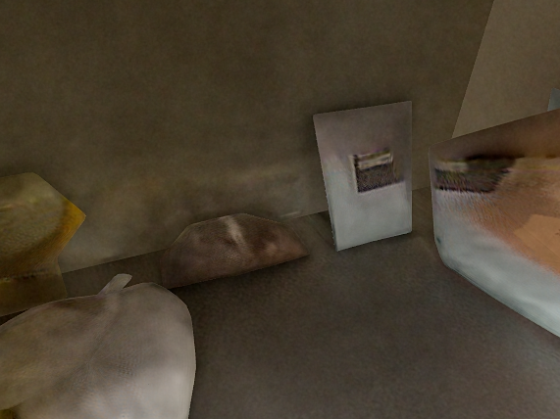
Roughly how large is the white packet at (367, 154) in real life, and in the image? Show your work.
Real size ≈ 14.1 cm
Opposite edges: (361, 107), (380, 238)
Apparent size = √((380 − 361)² + (238 − 107)²) = 132 px
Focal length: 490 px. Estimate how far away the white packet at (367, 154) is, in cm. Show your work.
Distance = focal length × real size ÷ apparent size = 490 × 14.1 ÷ 132 = 52.3 cm
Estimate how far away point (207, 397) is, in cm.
36.3
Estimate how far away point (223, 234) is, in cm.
45.7
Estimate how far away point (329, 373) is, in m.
0.388
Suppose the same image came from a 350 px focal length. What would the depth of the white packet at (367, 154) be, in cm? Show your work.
Distance = focal length × real size ÷ apparent size = 350 × 14.1 ÷ 132 = 37.4 cm
